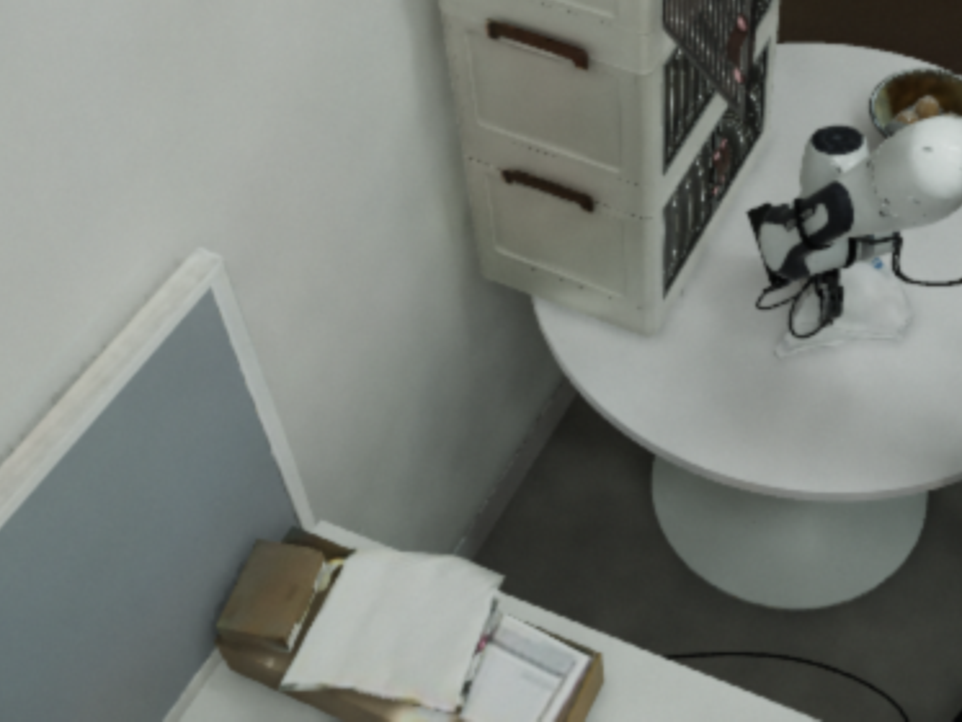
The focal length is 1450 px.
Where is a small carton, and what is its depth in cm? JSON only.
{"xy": [274, 607], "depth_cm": 177.7}
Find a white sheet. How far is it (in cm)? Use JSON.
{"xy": [424, 648], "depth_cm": 176.6}
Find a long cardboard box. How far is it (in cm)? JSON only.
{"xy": [248, 658], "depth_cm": 178.3}
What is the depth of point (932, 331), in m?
2.166
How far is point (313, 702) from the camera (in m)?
1.807
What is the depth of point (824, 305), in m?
2.063
